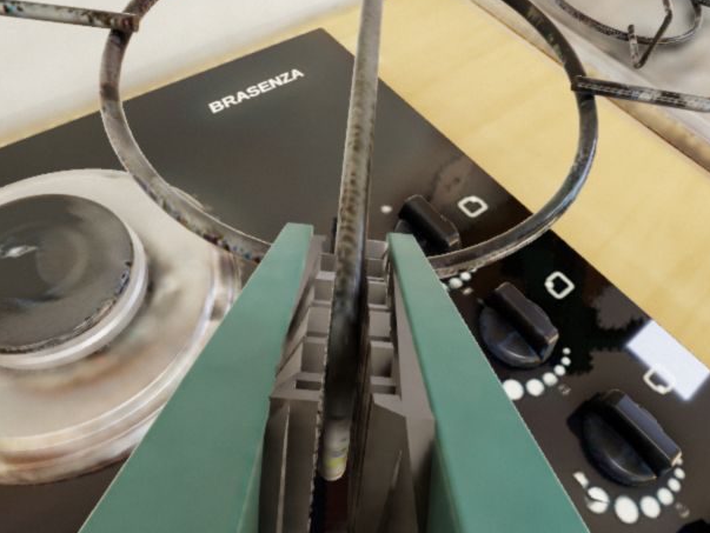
The estimated distance from point (417, 260) to the burner cap seen at (22, 247) is 0.17 meters.
As far as I can tell, the hob knob seen at (509, 339) is 0.20 meters from the camera.
The z-distance from the camera to the burner cap seen at (22, 247) is 0.17 meters.
The nearer to the camera, of point (132, 100) and point (108, 104), is point (108, 104).
